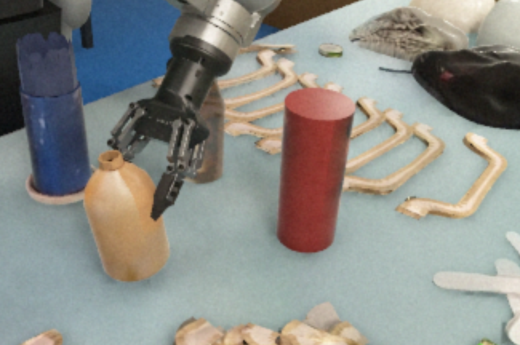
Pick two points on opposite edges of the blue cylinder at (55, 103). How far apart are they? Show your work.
Real span ≈ 21.0 cm
Edges: (50, 31), (62, 204)
Span in pixels = sqrt((62 - 50)^2 + (204 - 31)^2) = 173 px
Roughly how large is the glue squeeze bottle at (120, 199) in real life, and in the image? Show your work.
Real span ≈ 14.1 cm
Edges: (108, 150), (140, 281)
Span in pixels = sqrt((140 - 108)^2 + (281 - 150)^2) = 135 px
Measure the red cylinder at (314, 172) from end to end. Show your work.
Real span ≈ 19.5 cm
Edges: (309, 252), (320, 87)
Span in pixels = sqrt((320 - 309)^2 + (252 - 87)^2) = 165 px
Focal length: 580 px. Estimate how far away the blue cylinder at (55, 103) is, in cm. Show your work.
Depth = focal length * real span / span in pixels = 580 * 21.0 / 173 = 70.4 cm
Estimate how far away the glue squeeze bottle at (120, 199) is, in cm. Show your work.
Depth = focal length * real span / span in pixels = 580 * 14.1 / 135 = 60.6 cm
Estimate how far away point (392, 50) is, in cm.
127.2
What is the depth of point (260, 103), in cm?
102.0
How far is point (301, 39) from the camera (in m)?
1.316
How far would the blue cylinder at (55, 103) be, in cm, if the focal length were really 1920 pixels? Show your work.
Depth = focal length * real span / span in pixels = 1920 * 21.0 / 173 = 233.1 cm
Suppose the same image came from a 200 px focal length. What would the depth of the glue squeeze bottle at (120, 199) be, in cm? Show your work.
Depth = focal length * real span / span in pixels = 200 * 14.1 / 135 = 20.9 cm
